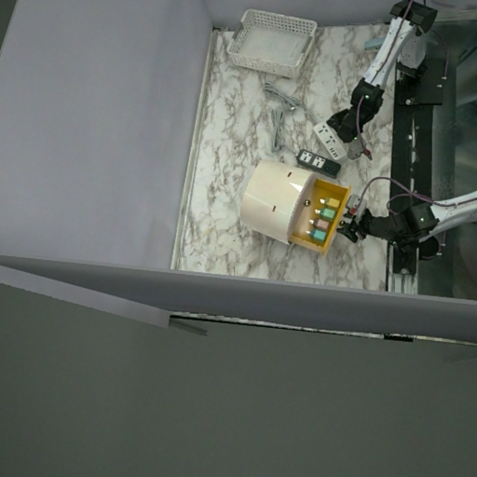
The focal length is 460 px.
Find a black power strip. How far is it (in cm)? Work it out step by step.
Position in the image: (323, 169)
Edge pixels: (295, 154), (340, 172)
Size in pixels = √((340 − 295)² + (172 − 154)²) = 48 px
True size ≈ 17.7 cm
Depth = focal length × true size ÷ size in pixels = 460 × 17.7 ÷ 48 = 169.6 cm
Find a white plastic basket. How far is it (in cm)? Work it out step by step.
Position in the image: (279, 44)
Edge pixels: (233, 33), (309, 51)
Size in pixels = √((309 − 233)² + (51 − 33)²) = 78 px
True size ≈ 29.8 cm
Depth = focal length × true size ÷ size in pixels = 460 × 29.8 ÷ 78 = 175.7 cm
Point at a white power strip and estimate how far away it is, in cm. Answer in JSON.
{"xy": [320, 132], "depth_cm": 162.9}
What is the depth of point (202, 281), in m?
0.69
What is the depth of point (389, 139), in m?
1.60
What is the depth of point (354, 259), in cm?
150.7
